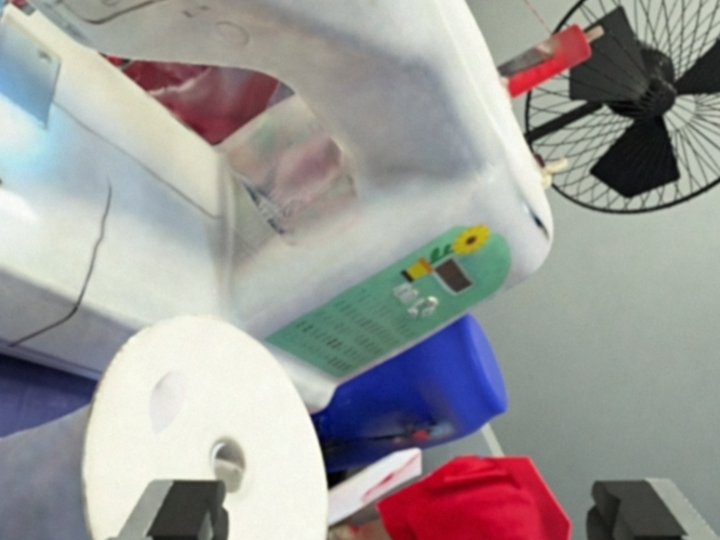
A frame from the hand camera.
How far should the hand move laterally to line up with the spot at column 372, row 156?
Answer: 7 millimeters to the left
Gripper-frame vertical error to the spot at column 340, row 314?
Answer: 57 millimeters down
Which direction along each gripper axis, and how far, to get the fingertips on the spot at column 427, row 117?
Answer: 21 millimeters to the right / 73 millimeters up / 189 millimeters forward
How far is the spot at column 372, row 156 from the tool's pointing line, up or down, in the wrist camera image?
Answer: 51 millimeters up
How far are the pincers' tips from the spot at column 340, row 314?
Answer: around 250 millimeters
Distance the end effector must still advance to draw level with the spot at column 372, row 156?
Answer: around 226 millimeters
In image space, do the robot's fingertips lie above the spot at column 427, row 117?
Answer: no
